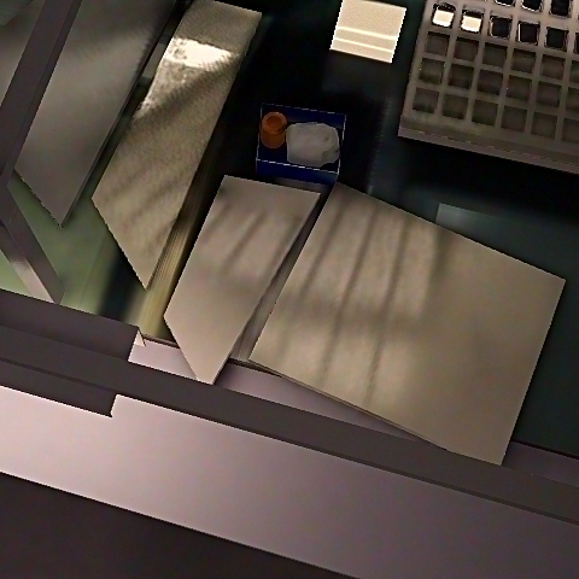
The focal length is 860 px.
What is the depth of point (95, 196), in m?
1.620
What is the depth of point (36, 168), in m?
1.633
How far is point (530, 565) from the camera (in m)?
1.433
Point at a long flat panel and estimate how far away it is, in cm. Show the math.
Location: (162, 163)
Edges: (131, 120), (204, 151)
Size in pixels = √((204 − 131)² + (151 − 120)²) = 79 px
True size ≈ 16.0 cm
Distance = focal length × true size ÷ size in pixels = 860 × 16.0 ÷ 79 = 174.2 cm
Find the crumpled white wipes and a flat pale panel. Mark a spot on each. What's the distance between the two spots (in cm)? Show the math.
Crumpled white wipes: at (320, 140), depth ≈ 160.1 cm
Flat pale panel: at (205, 316), depth ≈ 153.2 cm
Difference across the image ≈ 38.9 cm
Depth difference = 160.1 − 153.2 = 6.9 cm
Straight-line distance = √(difference across the image² + depth difference²) = √(38.9² + 6.9²) = 39.5 cm
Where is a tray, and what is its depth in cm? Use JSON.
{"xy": [512, 115], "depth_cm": 162.4}
